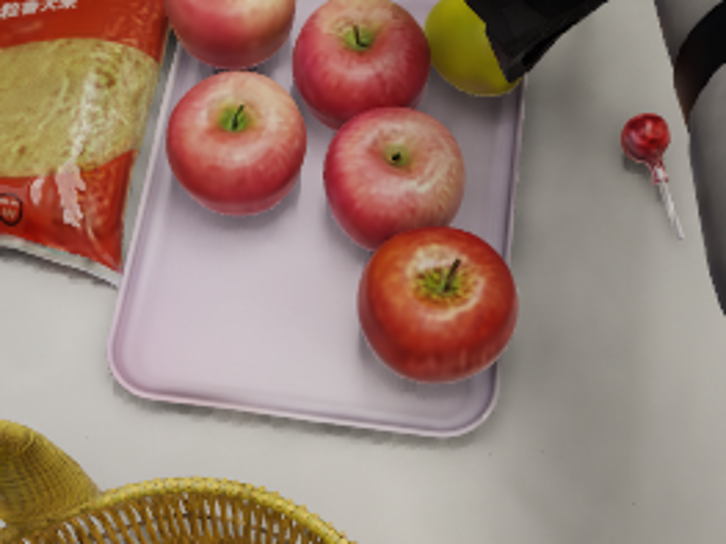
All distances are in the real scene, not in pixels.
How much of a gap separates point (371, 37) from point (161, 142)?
141mm

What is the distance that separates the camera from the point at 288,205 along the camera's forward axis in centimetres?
73.8

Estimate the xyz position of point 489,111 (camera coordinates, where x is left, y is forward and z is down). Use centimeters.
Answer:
(-7.7, 76.4, -9.8)

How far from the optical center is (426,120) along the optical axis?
0.690 m

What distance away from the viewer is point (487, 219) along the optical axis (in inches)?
28.85

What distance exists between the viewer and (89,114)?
0.722 m

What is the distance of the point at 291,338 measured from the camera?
2.304 feet

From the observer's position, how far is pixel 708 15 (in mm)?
338

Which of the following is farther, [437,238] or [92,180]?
[92,180]

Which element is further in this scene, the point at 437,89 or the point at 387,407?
the point at 437,89

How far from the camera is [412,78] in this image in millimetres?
714

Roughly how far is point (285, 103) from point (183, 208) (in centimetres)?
9.7

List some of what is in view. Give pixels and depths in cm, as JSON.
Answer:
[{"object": "yellow wicker handbasket", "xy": [4, 462], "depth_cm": 50.4}, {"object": "red apple", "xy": [230, 122], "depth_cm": 69.4}, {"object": "red lollipop", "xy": [644, 136], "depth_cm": 73.0}]

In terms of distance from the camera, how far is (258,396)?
68.7 cm

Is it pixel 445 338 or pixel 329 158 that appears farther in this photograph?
pixel 329 158

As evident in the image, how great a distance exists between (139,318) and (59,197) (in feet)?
0.273

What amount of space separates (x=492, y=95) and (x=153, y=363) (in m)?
0.252

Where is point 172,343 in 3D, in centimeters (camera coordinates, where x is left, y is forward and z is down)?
(10.8, 70.1, 4.1)
